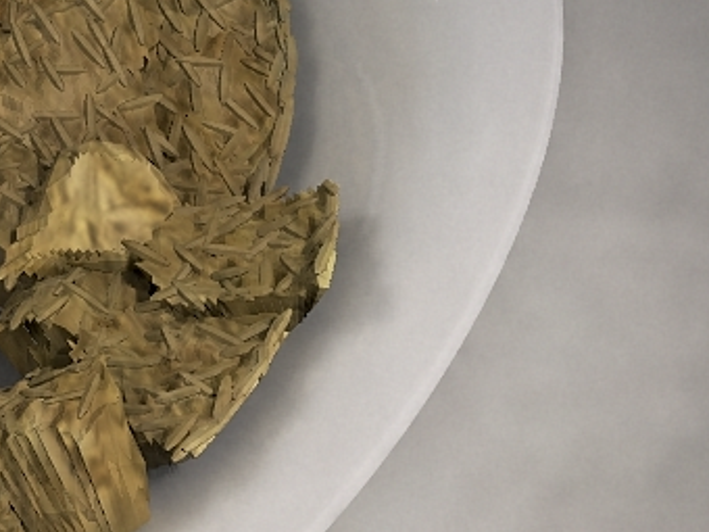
From the lens, point (628, 389) is about 47 centimetres away.
Seen from the camera, point (353, 397) lies at a depth of 42 centimetres.
The z-distance from the camera to point (15, 485) is 42 centimetres.
The z-distance from the camera to point (628, 495) is 46 centimetres.
